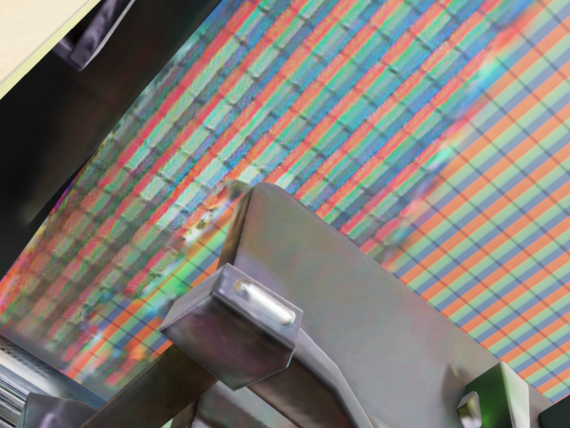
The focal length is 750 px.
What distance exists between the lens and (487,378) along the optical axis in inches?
15.59

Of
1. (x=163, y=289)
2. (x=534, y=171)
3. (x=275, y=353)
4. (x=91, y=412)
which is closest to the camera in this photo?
(x=275, y=353)

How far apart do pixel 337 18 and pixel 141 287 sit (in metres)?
0.456

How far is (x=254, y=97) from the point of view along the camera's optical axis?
870 mm

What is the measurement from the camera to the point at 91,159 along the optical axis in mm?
931

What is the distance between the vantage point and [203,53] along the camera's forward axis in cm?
84.9

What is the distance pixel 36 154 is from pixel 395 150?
421 millimetres

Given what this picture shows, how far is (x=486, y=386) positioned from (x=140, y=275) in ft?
2.272

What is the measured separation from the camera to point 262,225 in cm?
36.9

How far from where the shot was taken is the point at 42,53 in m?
0.336

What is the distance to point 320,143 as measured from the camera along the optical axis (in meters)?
0.894

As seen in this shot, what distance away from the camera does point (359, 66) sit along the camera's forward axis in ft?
2.763

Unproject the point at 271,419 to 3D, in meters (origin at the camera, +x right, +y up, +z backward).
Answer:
(-0.005, -0.076, -0.275)

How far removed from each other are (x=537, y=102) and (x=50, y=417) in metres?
0.716

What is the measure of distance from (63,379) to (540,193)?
884mm

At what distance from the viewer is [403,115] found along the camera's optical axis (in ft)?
2.849

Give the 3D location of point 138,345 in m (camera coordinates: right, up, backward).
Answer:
(-0.215, -0.193, -1.090)

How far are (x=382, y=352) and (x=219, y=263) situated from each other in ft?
0.302

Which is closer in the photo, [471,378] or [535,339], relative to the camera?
[471,378]

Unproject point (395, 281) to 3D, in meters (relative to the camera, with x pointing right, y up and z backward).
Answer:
(0.065, -0.039, -0.437)

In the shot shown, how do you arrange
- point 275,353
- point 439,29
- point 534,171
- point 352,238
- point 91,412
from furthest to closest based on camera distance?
1. point 352,238
2. point 534,171
3. point 439,29
4. point 91,412
5. point 275,353

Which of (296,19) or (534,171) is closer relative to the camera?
(296,19)
